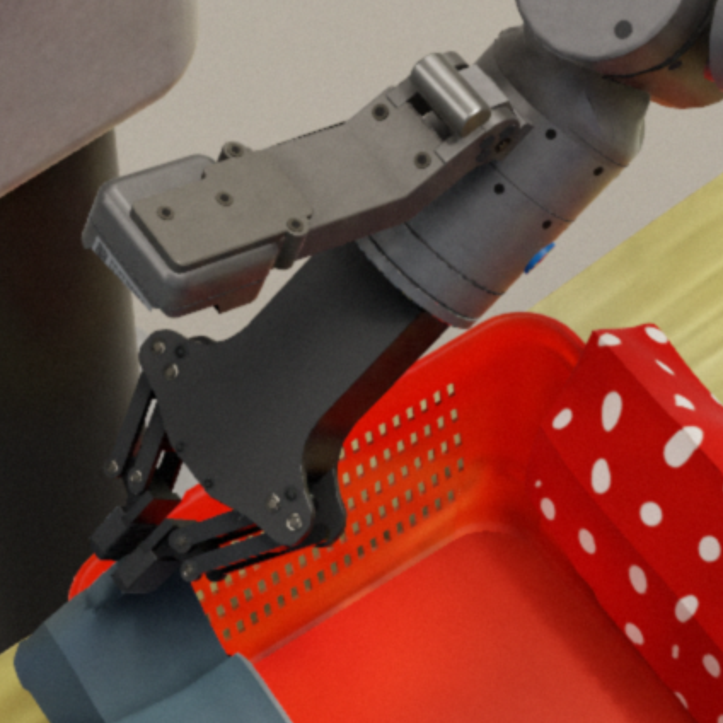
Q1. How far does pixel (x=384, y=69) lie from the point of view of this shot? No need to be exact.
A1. ~223 cm

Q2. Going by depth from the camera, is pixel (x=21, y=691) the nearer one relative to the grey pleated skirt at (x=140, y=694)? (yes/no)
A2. No

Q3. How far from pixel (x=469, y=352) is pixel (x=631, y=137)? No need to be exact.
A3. ~32 cm

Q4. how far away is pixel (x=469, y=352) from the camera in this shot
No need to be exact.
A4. ~105 cm

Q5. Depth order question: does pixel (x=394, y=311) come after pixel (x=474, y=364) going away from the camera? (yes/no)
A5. No

